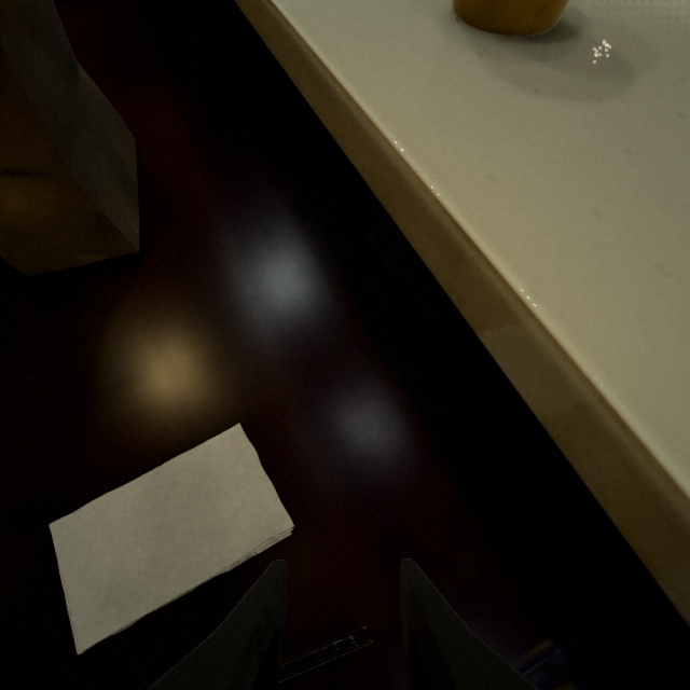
Q1. What would it take, sideways and vertically, for the arm to point at the spot at x=553, y=381? Use inches. Answer in JSON. Count right and up as positive.
A1. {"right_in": 2.4, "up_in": 1.9}

Q2. Is the gripper currently to the right of the white napkin at pixel x=201, y=532, so that it must move left? Answer in JSON.
A2. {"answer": true}

Q3. For alignment with the spot at x=51, y=171, how should the TCP move sideways and vertically in the tool frame? Use inches. Answer in JSON. Positive means right and up.
A3. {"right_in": -9.5, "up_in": 5.5}

Q4. Compute the distance along the gripper's forward axis from the finger tips to the white napkin at pixel x=201, y=532. Use inches. Answer in JSON.
A4. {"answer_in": 6.1}

Q5. In a straight line, how far is the spot at x=451, y=156 from the fingertips? Use inches. Answer in JSON.
A5. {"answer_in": 5.8}

